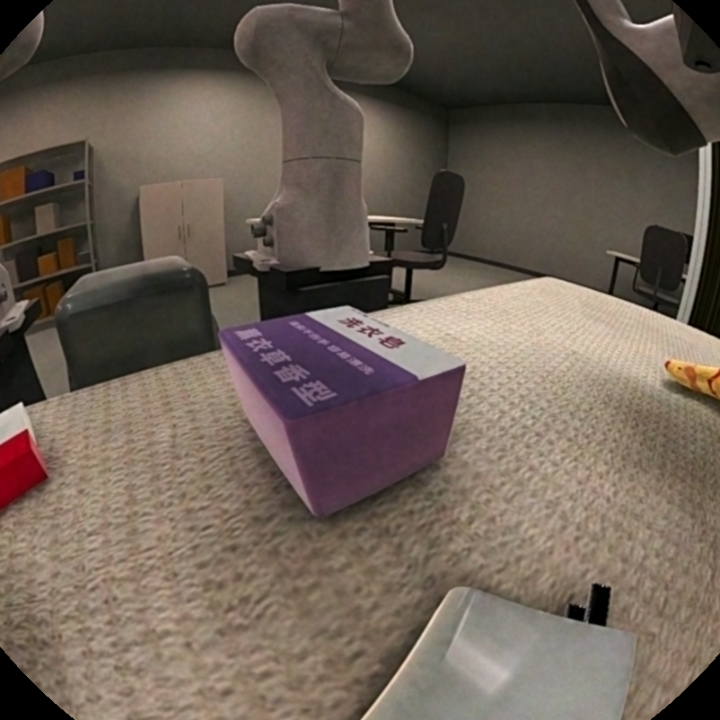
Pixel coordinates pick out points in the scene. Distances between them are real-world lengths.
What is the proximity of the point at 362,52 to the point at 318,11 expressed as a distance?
3.35 inches

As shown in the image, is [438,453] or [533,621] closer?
[533,621]

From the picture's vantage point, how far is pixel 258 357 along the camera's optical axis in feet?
0.326

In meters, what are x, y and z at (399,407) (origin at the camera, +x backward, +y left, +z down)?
(-0.091, -0.011, 0.013)

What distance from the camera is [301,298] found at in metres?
0.365

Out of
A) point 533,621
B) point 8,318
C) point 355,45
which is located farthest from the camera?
point 355,45

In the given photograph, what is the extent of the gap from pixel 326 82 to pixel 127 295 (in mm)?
341

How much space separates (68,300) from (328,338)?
35.1 centimetres

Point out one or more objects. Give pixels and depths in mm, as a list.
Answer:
- white charger (460, 678): 34 mm
- purple soap package (346, 378): 90 mm

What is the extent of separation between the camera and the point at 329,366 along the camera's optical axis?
0.314 feet

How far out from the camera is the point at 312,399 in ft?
0.262

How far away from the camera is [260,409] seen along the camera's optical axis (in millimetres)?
95

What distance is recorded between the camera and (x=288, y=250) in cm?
37.3

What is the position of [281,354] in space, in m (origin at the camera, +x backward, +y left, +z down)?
(-0.102, 0.025, -0.002)

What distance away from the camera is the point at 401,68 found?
318 millimetres

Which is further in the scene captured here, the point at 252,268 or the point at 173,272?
the point at 252,268

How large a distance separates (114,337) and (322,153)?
325mm

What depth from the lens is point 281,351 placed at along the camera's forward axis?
104mm
